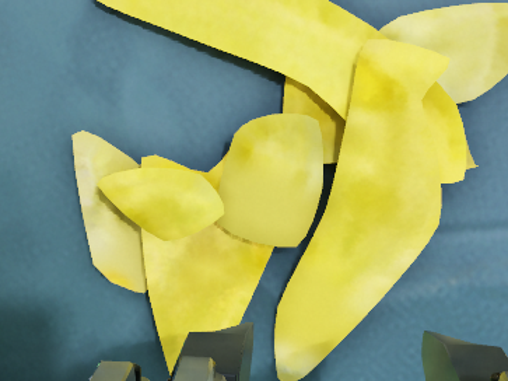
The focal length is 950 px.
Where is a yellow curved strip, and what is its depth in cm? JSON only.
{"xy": [377, 199], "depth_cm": 28.0}
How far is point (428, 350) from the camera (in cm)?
22.2
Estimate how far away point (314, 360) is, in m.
0.30
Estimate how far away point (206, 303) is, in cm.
29.7
